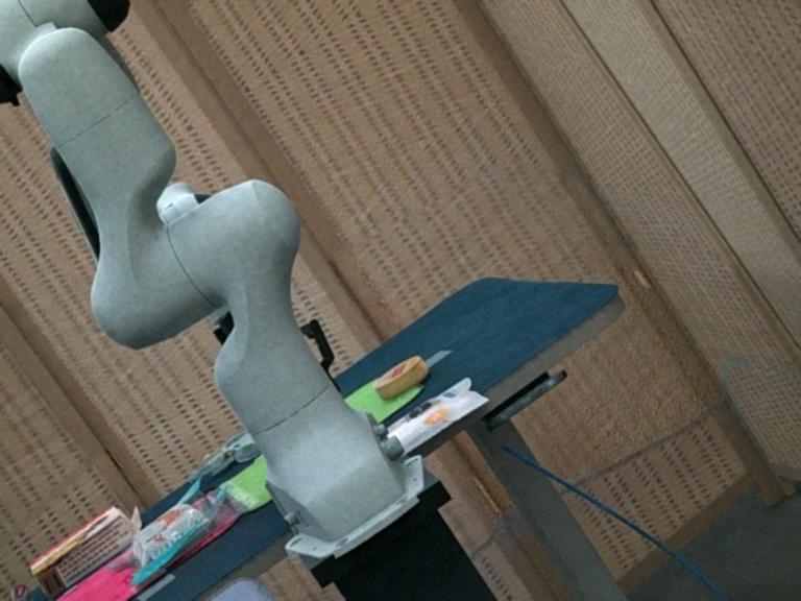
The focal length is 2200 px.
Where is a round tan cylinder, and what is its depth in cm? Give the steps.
Position in the image: (394, 381)
Edge pixels: (377, 394), (425, 363)
Size in pixels = sqrt((425 - 377)**2 + (394 - 363)**2) = 57 px
True size ~ 7.8 cm
Depth = focal length * true size / size in pixels = 2200 * 7.8 / 57 = 301.1 cm
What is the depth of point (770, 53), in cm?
263.2
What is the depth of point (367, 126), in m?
3.825
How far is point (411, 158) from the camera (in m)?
3.851
